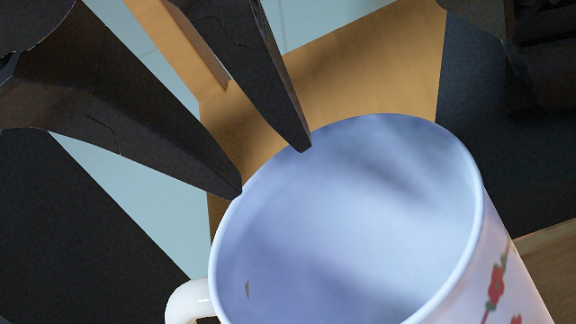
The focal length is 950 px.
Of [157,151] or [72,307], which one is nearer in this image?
[157,151]

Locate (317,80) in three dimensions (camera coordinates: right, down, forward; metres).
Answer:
(0.031, -0.087, 1.013)

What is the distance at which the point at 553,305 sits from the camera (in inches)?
14.78

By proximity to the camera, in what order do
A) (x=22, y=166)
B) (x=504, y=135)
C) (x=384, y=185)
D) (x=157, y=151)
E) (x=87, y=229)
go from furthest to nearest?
(x=87, y=229) > (x=22, y=166) > (x=504, y=135) > (x=384, y=185) > (x=157, y=151)

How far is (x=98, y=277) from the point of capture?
0.721m

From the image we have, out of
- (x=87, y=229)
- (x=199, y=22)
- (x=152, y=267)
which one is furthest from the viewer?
(x=152, y=267)

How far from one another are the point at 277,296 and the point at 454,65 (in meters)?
0.211

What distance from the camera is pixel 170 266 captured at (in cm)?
80.6

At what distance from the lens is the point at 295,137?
239 millimetres

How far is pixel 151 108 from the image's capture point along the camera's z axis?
237mm

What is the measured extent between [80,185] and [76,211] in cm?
2.1

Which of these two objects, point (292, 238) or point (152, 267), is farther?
point (152, 267)

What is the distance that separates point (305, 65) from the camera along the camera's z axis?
3.408 feet

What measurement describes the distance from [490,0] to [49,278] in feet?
1.367

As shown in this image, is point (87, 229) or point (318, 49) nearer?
point (87, 229)

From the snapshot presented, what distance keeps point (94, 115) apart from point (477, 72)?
0.295 metres

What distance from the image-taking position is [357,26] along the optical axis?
3.411 feet

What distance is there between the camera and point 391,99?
0.942 metres

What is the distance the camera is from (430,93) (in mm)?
922

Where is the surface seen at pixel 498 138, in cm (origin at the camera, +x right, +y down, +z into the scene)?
(9.9, -1.1, 44.5)

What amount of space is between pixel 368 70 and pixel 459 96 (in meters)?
0.515

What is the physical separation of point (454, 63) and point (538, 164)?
88 millimetres

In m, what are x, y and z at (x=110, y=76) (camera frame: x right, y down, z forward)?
(-0.043, -0.021, 0.231)
